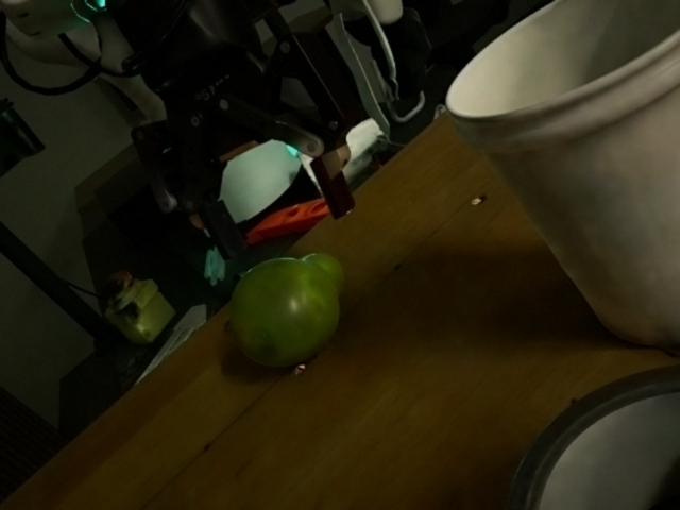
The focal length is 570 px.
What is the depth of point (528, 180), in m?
0.185
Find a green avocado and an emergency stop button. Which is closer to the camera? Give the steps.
Green avocado: at (275, 293), depth ≈ 31.2 cm
Emergency stop button: at (142, 308), depth ≈ 73.5 cm
Comparison: 31.2 < 73.5
Closer: green avocado
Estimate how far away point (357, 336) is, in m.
0.335
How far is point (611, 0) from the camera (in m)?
0.208
